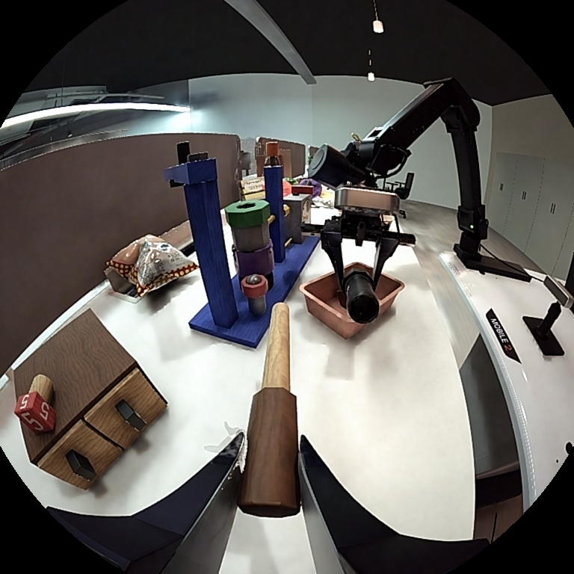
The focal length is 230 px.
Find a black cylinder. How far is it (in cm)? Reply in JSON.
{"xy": [365, 304], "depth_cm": 25.4}
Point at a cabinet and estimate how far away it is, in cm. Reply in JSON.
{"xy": [107, 406], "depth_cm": 13.3}
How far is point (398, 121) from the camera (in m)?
0.271
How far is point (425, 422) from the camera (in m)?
0.178
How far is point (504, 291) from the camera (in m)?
0.364
